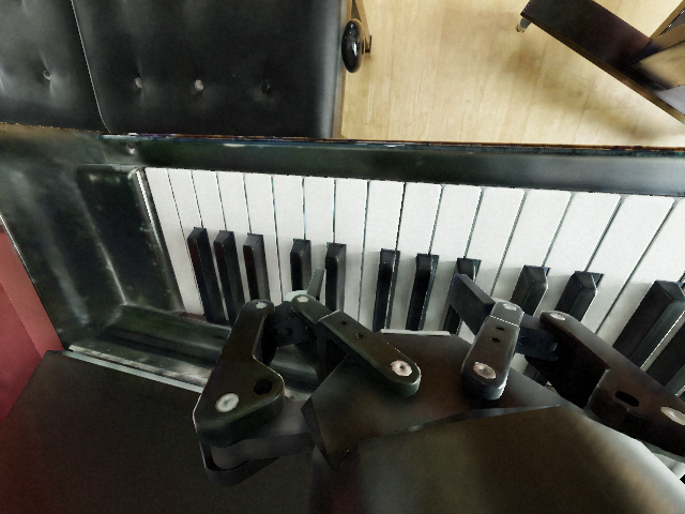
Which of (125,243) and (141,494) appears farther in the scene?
(125,243)

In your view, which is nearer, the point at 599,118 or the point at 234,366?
the point at 234,366

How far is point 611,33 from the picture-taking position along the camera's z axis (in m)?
0.529

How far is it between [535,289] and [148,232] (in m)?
0.309

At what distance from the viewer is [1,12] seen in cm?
45.0

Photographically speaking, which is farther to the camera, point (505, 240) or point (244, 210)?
point (244, 210)

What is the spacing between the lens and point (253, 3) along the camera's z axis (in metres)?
0.361

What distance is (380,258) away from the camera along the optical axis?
0.173 meters

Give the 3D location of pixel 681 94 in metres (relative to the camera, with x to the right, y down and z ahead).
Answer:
(0.766, -0.367, 0.537)

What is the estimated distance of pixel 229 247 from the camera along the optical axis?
0.665ft

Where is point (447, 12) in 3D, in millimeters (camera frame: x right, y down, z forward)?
(299, -693, 673)

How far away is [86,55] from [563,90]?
1.136 m

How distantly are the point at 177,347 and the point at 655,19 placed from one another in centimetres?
120.8

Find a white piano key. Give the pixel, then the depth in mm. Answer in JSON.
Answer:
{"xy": [382, 201], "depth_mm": 163}

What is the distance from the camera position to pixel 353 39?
0.370 metres

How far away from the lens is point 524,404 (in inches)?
2.75

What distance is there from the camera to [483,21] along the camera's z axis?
663mm

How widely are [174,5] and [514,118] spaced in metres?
0.862
